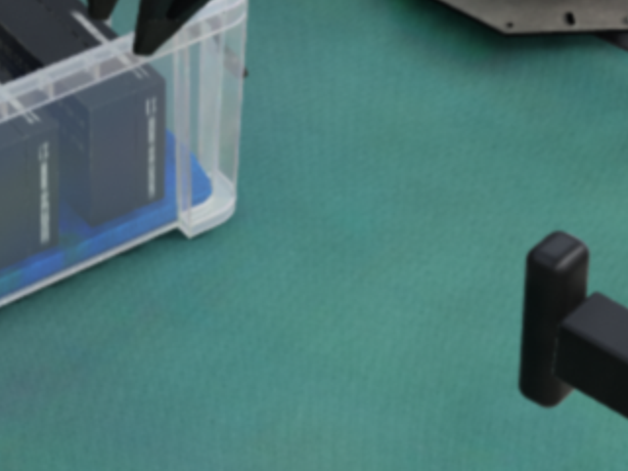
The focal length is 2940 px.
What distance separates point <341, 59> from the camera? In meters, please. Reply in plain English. From where the picture was taken, point <341, 59> is about 1.88 m away.
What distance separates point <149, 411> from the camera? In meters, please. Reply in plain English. From where the picture was taken, point <149, 411> is about 1.64 m away.
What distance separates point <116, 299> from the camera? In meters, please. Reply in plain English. From where the picture was taken, point <116, 299> is about 1.70 m away.
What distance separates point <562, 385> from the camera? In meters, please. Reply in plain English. From where the picture was taken, point <562, 385> is about 1.41 m away.
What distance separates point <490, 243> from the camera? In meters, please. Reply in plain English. From where the picture was taken, point <490, 243> is about 1.75 m away.
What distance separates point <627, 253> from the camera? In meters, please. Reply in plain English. From where the picture was taken, point <627, 253> is about 1.75 m away.
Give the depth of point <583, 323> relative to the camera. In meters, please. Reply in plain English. The distance between the lens and point <583, 323> is 1.37 m.
